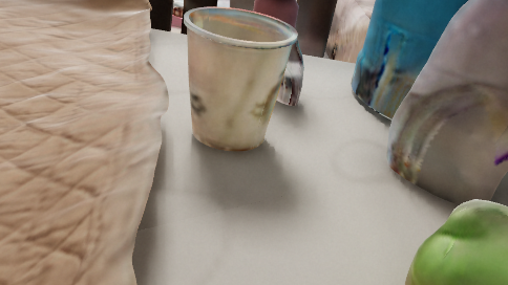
Does a 0.99 inches opening suffice to grasp the white cup across its width? (yes/no) no
I'm curious how long the white cup is. (in inches) Round it. 4 inches.
